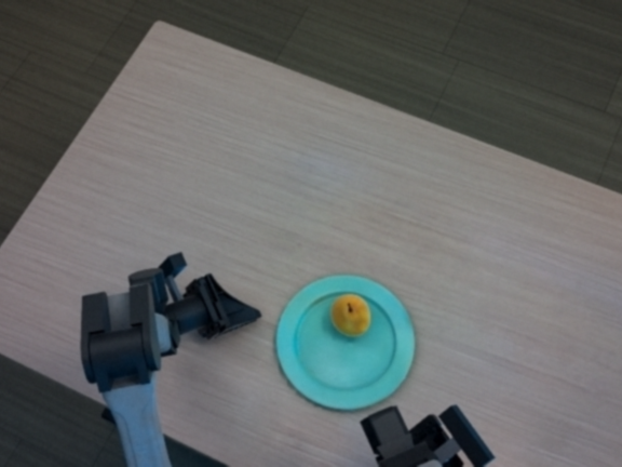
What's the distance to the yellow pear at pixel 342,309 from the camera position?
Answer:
4.9 ft
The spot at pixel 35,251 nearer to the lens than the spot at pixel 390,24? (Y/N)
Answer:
Y
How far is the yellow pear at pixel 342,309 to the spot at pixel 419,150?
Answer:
1.3 ft
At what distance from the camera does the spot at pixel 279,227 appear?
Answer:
5.5 ft
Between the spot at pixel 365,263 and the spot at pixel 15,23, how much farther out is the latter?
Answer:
3.8 ft
